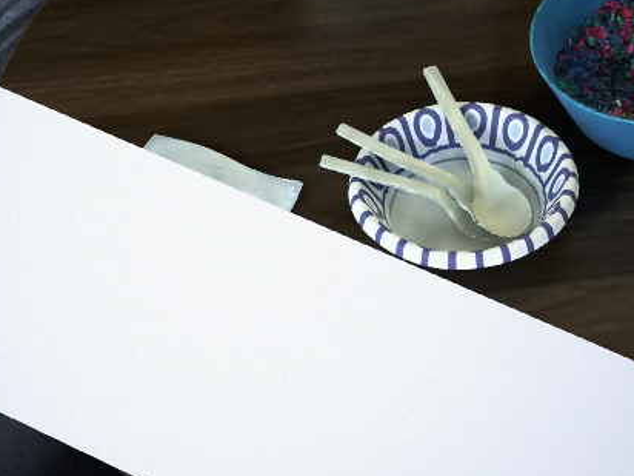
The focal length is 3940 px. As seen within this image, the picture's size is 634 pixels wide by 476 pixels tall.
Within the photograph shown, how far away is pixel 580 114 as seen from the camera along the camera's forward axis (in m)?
2.612

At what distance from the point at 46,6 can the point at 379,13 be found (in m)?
0.238

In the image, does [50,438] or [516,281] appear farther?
[50,438]

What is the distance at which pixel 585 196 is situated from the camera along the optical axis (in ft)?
8.636

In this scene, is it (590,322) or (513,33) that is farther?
(513,33)

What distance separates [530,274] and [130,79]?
34.2 centimetres

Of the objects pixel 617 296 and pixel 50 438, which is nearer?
pixel 617 296

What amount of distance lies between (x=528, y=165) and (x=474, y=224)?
5.7cm

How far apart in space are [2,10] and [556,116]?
1.187 meters

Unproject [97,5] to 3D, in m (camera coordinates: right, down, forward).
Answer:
(-0.156, -0.165, 2.804)

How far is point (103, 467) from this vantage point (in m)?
3.475

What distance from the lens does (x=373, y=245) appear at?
261.2 cm

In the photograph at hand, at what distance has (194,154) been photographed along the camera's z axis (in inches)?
105.25

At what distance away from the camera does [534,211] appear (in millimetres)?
2619

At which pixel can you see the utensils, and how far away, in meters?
(508,211), 2.603 meters

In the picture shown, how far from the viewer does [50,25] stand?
9.159 feet

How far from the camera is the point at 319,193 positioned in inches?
104.38

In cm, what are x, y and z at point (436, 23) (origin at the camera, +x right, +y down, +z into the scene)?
(8.4, -15.0, 276.5)
